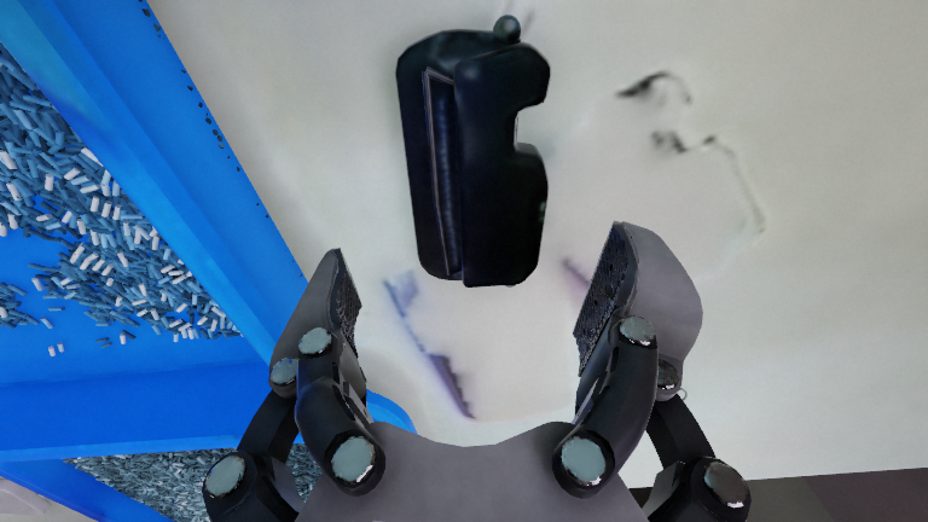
(1) The black holder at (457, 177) — how far ahead of the fingertips along the approach axis?
(a) 27 mm (b) 14 mm (c) 54 mm (d) 7 mm
Solution: (a) 27 mm
(2) What depth does the camera see pixel (468, 204) at?
(a) 333 mm (b) 220 mm (c) 145 mm
Solution: (c) 145 mm
(3) How far must the jaws travel forward to reach the level of pixel (502, 266)?
Solution: 11 mm.
